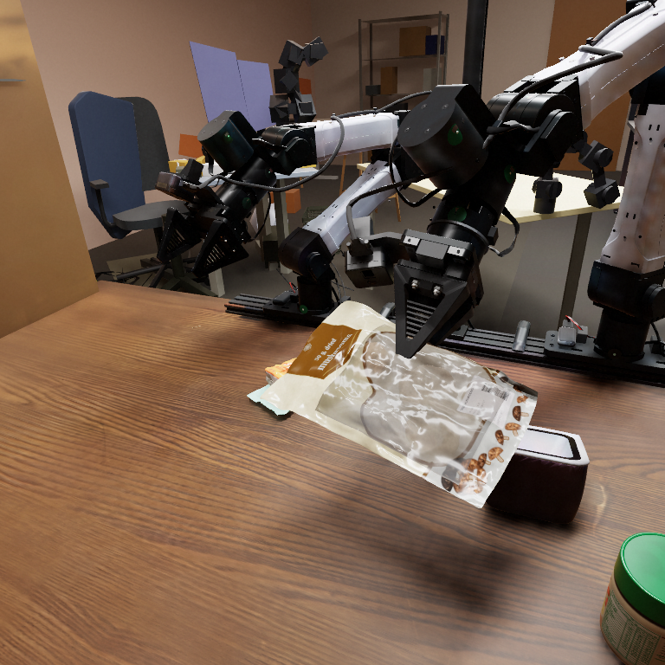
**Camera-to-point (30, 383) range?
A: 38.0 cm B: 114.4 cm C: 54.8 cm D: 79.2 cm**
D

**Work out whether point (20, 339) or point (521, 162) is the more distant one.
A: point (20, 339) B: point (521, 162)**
A

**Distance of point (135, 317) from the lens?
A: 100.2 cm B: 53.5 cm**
A

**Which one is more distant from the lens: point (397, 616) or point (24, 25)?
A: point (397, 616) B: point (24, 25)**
B

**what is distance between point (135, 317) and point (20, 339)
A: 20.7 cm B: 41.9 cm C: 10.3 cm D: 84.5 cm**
A

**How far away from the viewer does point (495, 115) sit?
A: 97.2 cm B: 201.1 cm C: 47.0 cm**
C

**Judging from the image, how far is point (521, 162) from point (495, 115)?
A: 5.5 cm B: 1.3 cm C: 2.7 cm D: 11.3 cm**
A

